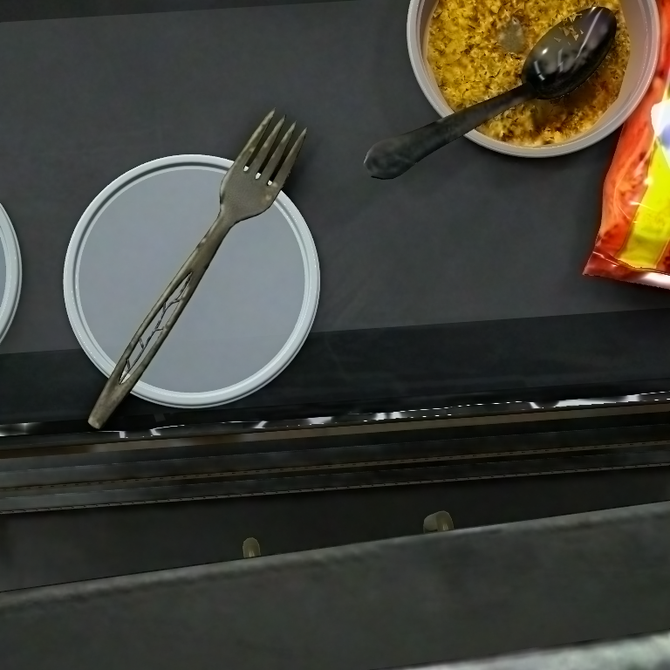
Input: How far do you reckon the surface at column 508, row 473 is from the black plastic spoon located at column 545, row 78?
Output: 0.68 m
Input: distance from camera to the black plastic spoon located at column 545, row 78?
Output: 0.97 m
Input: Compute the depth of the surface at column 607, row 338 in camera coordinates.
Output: 0.97 m
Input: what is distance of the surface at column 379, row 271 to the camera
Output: 0.97 m
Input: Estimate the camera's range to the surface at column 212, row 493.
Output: 1.60 m
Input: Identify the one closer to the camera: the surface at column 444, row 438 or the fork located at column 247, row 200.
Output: The fork located at column 247, row 200
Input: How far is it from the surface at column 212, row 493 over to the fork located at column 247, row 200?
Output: 0.67 m
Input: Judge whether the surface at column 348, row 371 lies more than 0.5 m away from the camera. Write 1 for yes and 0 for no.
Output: 1
